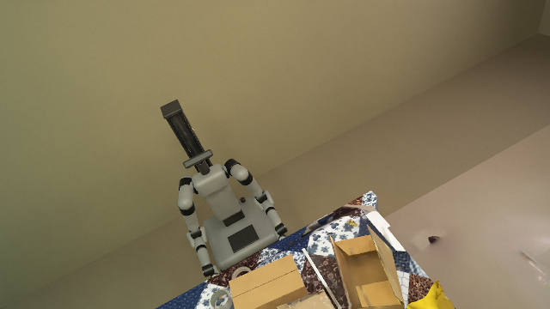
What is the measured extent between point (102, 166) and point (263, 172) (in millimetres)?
1313

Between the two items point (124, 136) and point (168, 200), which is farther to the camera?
point (168, 200)

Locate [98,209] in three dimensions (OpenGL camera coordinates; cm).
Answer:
(-137.5, -43.2, -263.1)

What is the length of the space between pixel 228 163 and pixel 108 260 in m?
1.581

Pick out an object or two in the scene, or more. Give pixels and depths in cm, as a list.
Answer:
- large open cardboard box (370, 263): 139.7 cm

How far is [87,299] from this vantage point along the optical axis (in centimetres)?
260.6

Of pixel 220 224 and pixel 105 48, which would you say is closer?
pixel 105 48

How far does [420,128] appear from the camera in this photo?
9.795 feet

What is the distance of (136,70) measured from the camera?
2.186 metres

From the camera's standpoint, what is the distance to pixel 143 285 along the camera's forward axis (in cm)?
256.0

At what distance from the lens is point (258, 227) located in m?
2.415

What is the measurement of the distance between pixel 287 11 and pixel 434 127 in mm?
1620

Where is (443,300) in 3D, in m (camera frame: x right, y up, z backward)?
(0.551, -0.478, -1.102)

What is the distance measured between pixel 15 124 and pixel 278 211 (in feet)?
6.118

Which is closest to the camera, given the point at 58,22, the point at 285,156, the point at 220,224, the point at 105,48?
the point at 58,22

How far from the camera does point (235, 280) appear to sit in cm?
136.9

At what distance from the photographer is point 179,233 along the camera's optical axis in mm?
2842

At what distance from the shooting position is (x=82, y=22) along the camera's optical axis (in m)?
1.930
